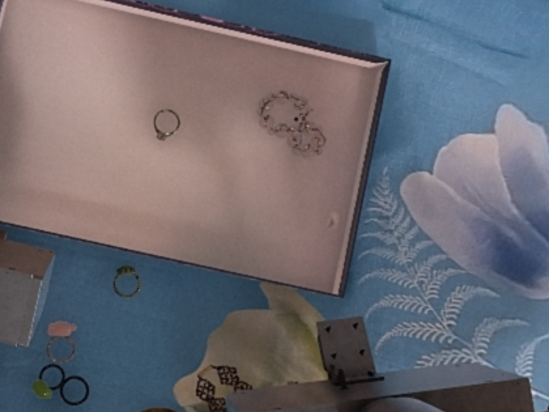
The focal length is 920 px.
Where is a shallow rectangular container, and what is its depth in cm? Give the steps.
Position in the image: (114, 183)
Endpoints: (145, 256), (200, 15)
Apparent size = √((200 − 145)² + (256 − 15)²) = 247 px
Actual size ≈ 19.2 cm
Depth = focal length × actual size / apparent size = 920 × 19.2 / 247 = 71.5 cm
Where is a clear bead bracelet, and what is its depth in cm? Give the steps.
Position in the image: (318, 145)
Endpoints: (264, 97), (324, 145)
Apparent size = √((324 − 264)² + (145 − 97)²) = 77 px
Actual size ≈ 6.0 cm
Depth = focal length × actual size / apparent size = 920 × 6.0 / 77 = 71.7 cm
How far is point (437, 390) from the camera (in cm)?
45.0
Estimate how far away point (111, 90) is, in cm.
72.5
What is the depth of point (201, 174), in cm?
72.3
